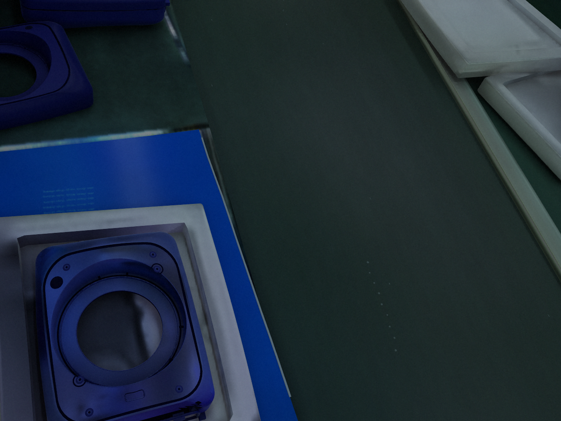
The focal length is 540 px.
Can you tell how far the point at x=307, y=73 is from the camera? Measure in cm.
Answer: roughly 102 cm
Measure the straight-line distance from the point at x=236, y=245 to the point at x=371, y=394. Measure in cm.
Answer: roughly 27 cm
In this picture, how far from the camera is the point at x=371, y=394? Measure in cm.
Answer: roughly 71 cm
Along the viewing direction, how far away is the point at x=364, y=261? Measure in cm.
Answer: roughly 82 cm
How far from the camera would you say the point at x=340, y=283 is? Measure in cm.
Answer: roughly 79 cm
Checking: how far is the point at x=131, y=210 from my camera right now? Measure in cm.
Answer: roughly 70 cm
